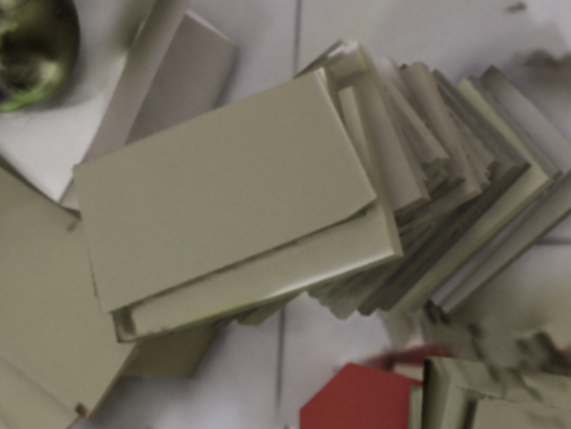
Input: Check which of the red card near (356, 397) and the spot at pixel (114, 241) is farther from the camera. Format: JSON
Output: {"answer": "red card near (356, 397)"}
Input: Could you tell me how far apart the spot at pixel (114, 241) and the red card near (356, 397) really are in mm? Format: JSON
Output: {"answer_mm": 364}
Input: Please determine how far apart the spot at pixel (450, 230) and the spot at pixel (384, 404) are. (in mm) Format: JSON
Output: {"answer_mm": 197}
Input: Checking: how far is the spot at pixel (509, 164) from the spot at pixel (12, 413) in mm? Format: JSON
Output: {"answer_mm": 463}
